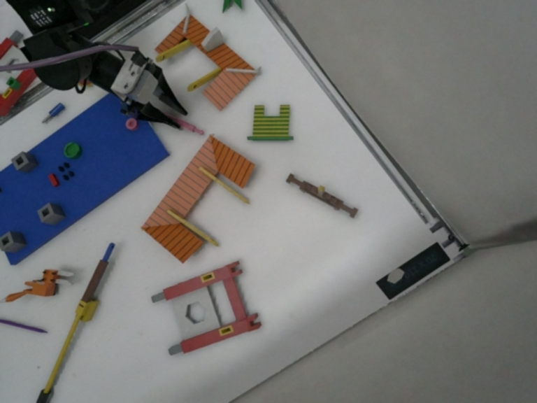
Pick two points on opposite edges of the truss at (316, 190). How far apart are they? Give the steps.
Physical size ≈ 12.9 cm
Opposite edges: (288, 176), (356, 212)
Size in the image = √((356 - 288)² + (212 - 176)²) = 77 px
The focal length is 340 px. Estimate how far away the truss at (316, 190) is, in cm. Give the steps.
Distance from the camera = focal length · physical size / size in the image = 340 · 12.9 / 77 = 57.0 cm
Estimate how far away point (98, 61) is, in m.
0.527
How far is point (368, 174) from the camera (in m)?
0.587
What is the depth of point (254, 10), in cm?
67.8
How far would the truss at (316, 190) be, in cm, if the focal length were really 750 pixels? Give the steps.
Distance from the camera = focal length · physical size / size in the image = 750 · 12.9 / 77 = 125.6 cm
